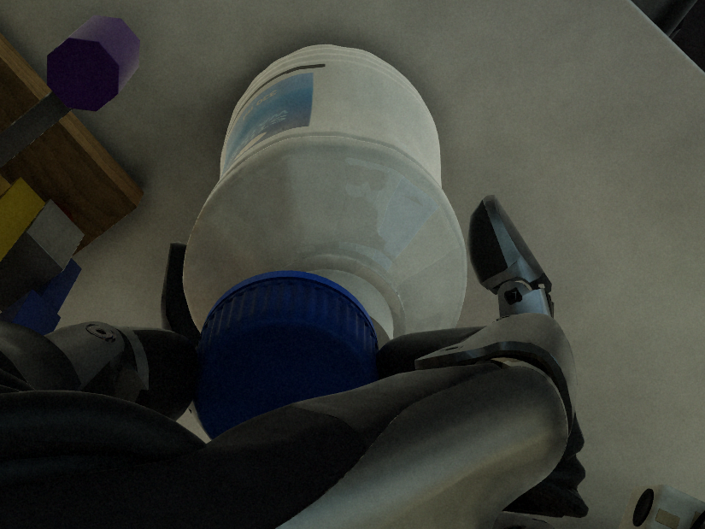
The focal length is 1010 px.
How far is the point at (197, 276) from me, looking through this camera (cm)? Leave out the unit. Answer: 22.0
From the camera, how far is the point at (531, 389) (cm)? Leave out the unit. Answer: 10.2
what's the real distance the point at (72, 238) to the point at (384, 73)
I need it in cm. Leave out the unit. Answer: 10.3
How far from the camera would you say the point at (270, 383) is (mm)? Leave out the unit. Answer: 160
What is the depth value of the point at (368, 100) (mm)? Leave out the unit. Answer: 260
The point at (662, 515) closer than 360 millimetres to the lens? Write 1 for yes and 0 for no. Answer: 1
